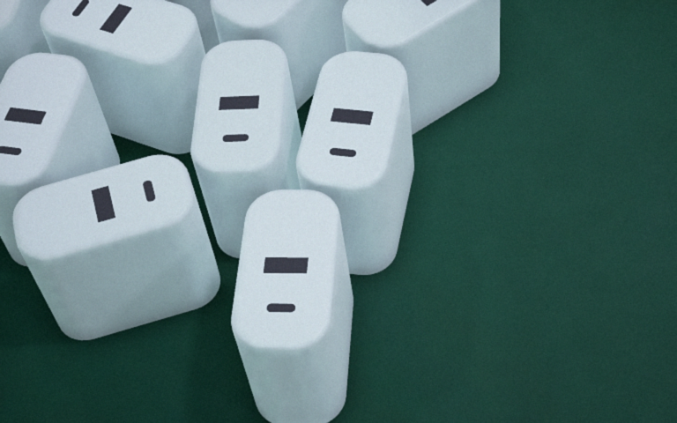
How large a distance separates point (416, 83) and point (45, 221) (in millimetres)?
113

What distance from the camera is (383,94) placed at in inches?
13.83

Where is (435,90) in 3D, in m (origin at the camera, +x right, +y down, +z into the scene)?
(0.029, -0.036, 0.387)

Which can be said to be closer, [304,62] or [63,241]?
[63,241]

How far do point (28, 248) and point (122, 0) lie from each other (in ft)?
0.287

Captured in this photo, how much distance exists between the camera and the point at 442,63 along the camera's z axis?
0.380 meters

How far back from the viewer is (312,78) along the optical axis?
40.3cm

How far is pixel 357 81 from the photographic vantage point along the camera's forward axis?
1.165 ft

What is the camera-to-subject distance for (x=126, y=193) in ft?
1.116

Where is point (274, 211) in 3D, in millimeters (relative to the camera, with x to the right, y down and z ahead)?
(-16, 0, 332)

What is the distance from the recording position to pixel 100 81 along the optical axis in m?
0.385

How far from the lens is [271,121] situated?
35.0cm

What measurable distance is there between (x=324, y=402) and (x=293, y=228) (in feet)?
0.148

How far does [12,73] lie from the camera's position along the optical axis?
1.211 ft

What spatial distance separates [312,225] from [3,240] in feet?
0.326

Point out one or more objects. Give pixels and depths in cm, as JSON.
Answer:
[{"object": "white casing", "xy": [129, 267], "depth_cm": 34.3}]

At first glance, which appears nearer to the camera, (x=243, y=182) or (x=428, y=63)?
(x=243, y=182)

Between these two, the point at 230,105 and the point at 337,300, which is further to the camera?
the point at 230,105
